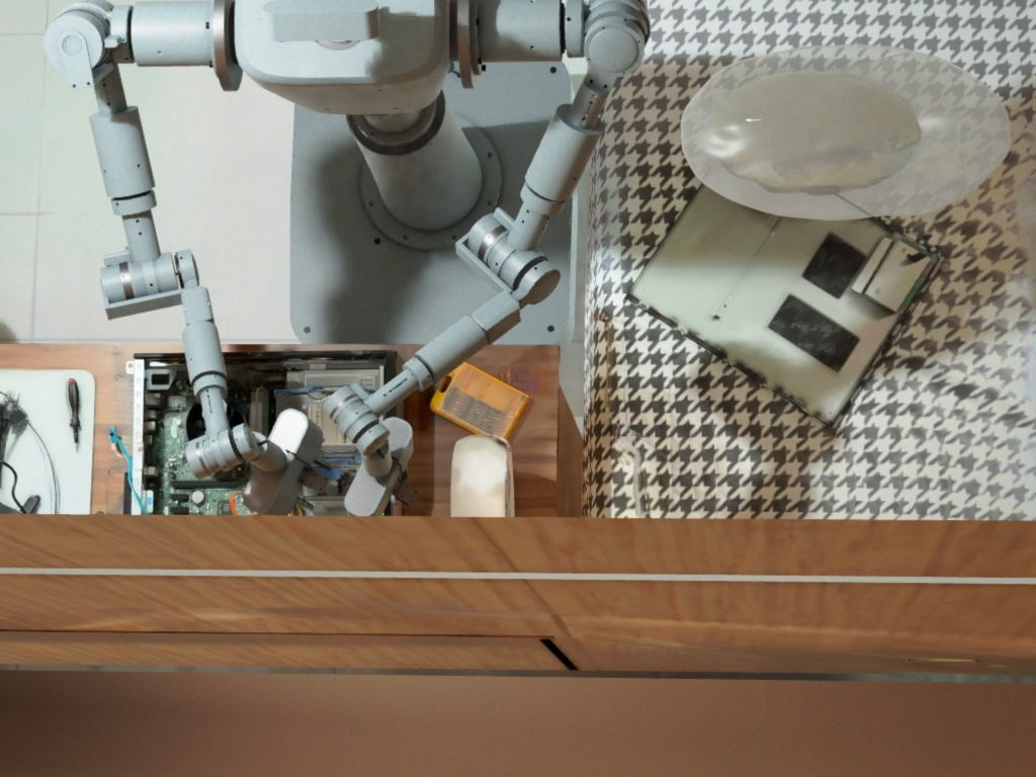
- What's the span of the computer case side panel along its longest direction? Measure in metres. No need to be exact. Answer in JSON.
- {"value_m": 0.4}
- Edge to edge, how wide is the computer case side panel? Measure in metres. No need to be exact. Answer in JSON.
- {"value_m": 0.3}
